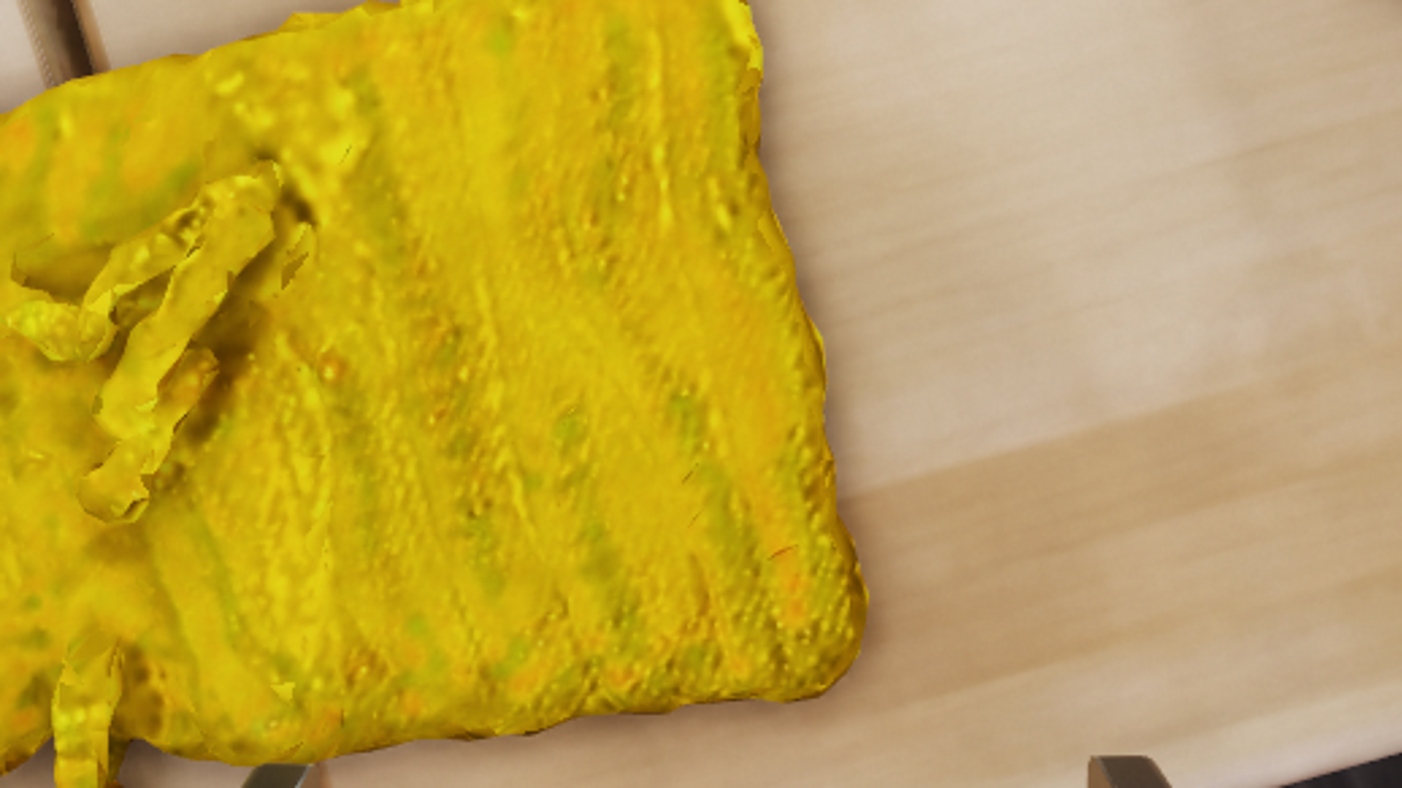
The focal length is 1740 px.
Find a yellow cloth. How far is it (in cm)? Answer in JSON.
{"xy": [204, 372], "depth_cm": 38.0}
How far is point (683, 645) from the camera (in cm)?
40.5
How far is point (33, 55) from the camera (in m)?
0.40
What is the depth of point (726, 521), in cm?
40.2
